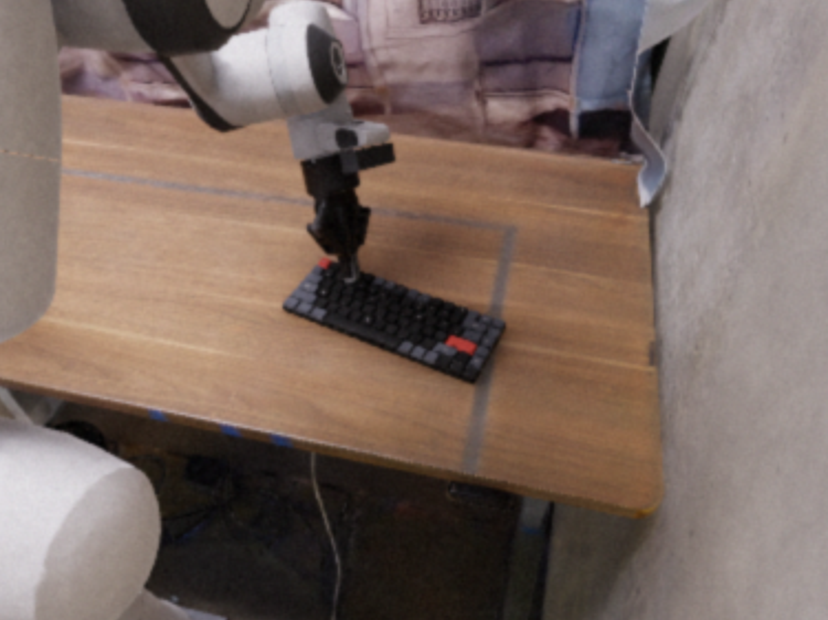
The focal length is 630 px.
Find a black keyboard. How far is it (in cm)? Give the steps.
Location: (354, 310)
Endpoints: (302, 280), (491, 354)
Size in the image = sqrt((491 - 302)**2 + (354 - 280)**2) = 203 px
Physical size ~ 30.4 cm
Depth = focal length * physical size / size in the image = 630 * 30.4 / 203 = 94.3 cm
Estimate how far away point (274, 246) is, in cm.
102.8
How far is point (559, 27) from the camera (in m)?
1.06
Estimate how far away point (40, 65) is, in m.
0.29
